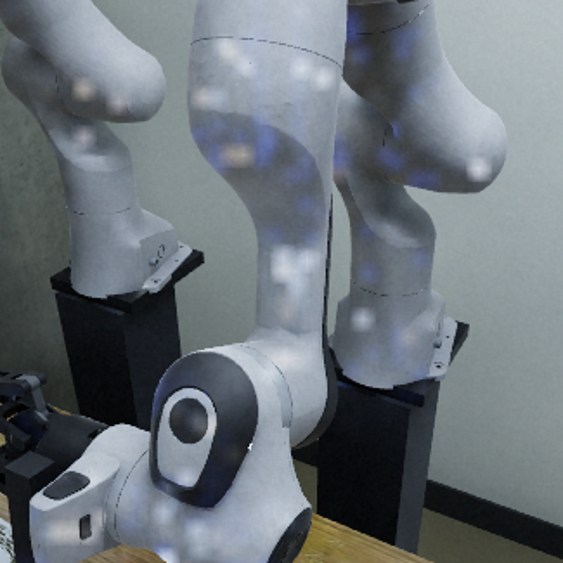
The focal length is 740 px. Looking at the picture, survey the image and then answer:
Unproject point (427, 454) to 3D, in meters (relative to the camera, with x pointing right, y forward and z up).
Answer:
(0.240, 1.176, -0.284)

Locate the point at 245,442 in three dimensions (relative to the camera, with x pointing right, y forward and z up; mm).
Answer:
(-24, 514, -114)

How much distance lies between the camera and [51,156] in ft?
5.907

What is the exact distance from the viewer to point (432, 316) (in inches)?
39.57

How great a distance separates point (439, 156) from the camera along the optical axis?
82.7 cm

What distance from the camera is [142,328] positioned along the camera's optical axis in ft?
4.182

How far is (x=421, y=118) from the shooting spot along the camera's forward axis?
2.628ft

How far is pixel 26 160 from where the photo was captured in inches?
68.53

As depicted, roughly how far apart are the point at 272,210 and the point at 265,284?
72 millimetres

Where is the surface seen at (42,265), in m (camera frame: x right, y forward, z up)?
(-0.574, 1.850, 0.033)

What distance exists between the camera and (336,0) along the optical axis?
0.518 meters

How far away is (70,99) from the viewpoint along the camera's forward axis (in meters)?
1.085

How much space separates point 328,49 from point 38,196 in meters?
1.411

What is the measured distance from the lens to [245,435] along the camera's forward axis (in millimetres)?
513
